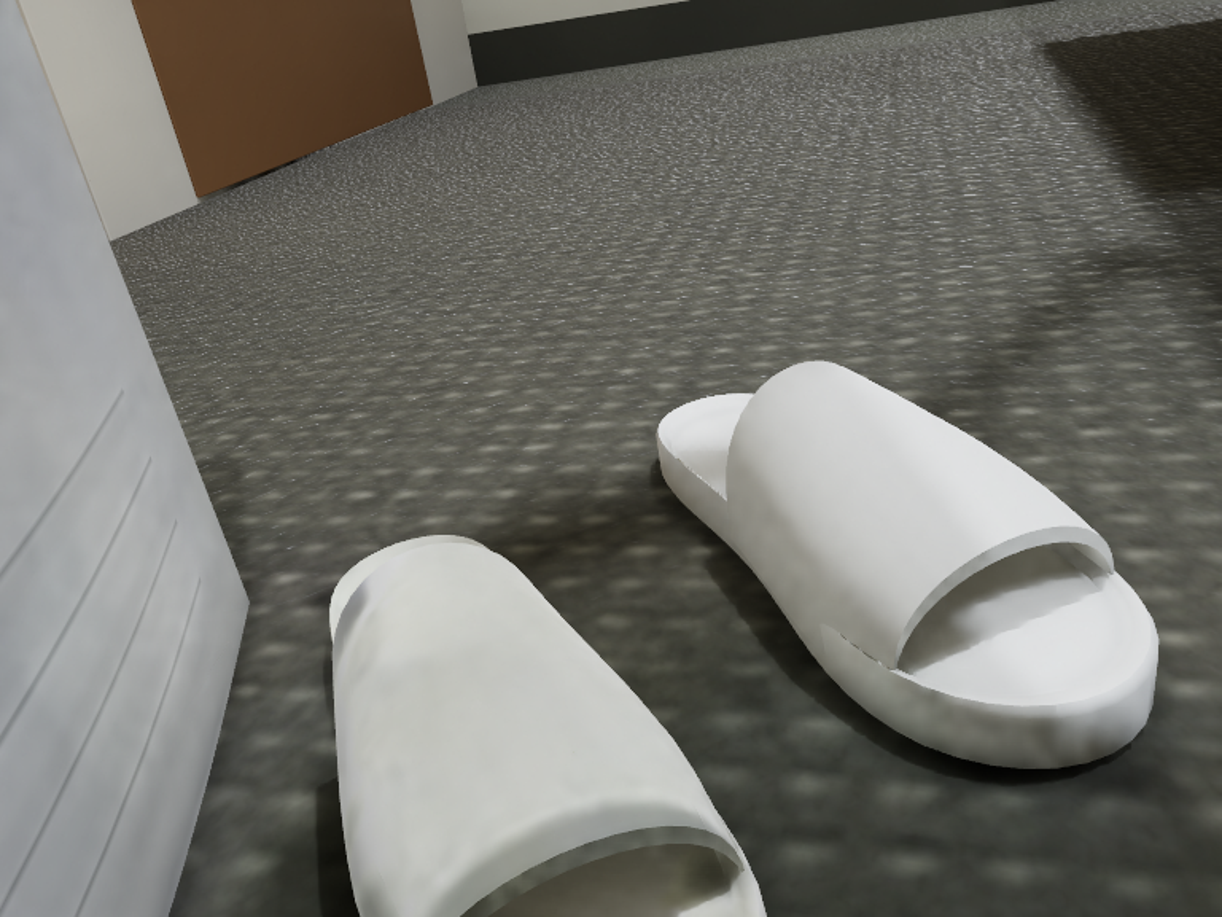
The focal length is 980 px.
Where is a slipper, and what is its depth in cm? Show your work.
Position in the image: (910, 542)
Opposite edges: (753, 394), (1112, 753)
Size in the image = √((1112 − 753)² + (753 − 394)²) = 508 px
Physical size ≈ 17.4 cm
Depth = focal length × physical size ÷ size in the image = 980 × 17.4 ÷ 508 = 33.6 cm
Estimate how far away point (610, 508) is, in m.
0.474
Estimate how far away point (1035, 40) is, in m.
1.636
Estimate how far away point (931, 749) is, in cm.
30.7
